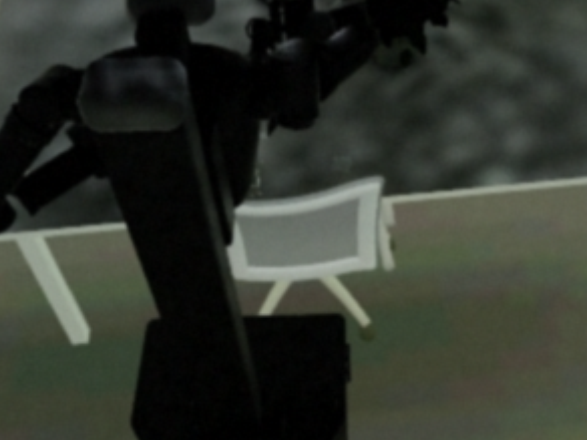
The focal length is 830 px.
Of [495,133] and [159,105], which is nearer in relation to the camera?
[159,105]

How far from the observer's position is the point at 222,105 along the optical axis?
1.48 metres

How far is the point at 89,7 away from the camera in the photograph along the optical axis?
2712mm

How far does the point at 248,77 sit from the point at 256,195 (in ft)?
2.15

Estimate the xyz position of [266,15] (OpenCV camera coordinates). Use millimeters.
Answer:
(-83, -641, 2626)

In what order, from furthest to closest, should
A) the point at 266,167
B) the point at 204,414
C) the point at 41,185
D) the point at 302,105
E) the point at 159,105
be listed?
1. the point at 266,167
2. the point at 204,414
3. the point at 41,185
4. the point at 302,105
5. the point at 159,105

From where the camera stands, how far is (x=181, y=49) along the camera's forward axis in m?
1.48

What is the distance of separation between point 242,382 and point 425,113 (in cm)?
90.7

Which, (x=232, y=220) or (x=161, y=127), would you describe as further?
(x=232, y=220)

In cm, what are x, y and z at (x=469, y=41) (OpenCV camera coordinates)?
(53.0, -54.0, 247.8)

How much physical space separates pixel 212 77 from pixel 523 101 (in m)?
1.13

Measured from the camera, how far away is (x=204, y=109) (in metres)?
1.48

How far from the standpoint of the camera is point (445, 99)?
2320 mm

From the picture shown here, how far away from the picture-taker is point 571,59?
239.3cm

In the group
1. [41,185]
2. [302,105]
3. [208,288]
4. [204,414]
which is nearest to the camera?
[302,105]

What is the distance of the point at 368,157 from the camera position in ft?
7.20

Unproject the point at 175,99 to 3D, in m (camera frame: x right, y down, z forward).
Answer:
(-0.173, -0.179, 1.256)

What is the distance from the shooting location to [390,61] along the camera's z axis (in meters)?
2.39

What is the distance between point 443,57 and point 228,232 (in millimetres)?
1124

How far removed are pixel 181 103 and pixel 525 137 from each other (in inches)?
48.07

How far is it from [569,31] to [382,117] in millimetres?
687

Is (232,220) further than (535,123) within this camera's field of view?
No

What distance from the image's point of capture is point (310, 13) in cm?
192.8
